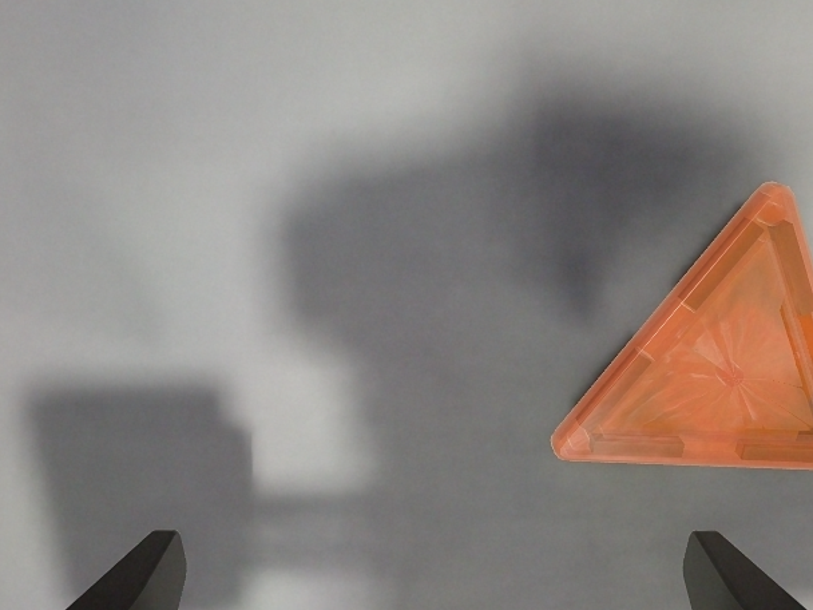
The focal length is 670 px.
Need the left-right offset of point <444, 154> wrt the fingertips. Report lengths in m.

0.002 m to the right

From fingertips to the orange triangle tile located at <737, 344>, what's the distance? Report lengths in m.

about 0.076 m

Which one is closer to the fingertips here, point <634, 500> or point <754, 4>?

point <634, 500>

Tell me how much farther the gripper must advance to line up with point <444, 154>. Report lengths in m.

about 0.044 m

